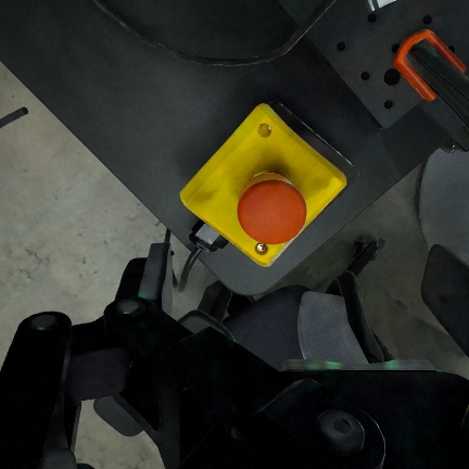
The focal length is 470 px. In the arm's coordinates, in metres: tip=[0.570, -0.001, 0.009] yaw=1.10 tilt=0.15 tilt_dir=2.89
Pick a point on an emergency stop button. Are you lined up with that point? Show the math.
Emergency stop button: pixel (277, 200)
Where the gripper would land: (268, 207)
Gap right in the image ≈ 0.004 m
Gap up in the image ≈ 0.005 m
Image right, in the arm's axes = (cos(yaw), sin(yaw)) = (cos(1.10), sin(1.10)) = (0.454, 0.891)
Image up, in the arm's axes = (-sin(yaw), cos(yaw)) = (-0.891, 0.454)
Move = gap right * image right + gap up * image up = 0.004 * (0.454, 0.891) + 0.005 * (-0.891, 0.454) = (-0.003, 0.006) m
Goal = tip + move = (0.570, -0.001) + (-0.003, 0.006) = (0.567, 0.005) m
Length of the move = sqrt((-0.003)^2 + 0.006^2) = 0.007 m
Lined up (within 0.02 m)? 0.007 < 0.02, so yes
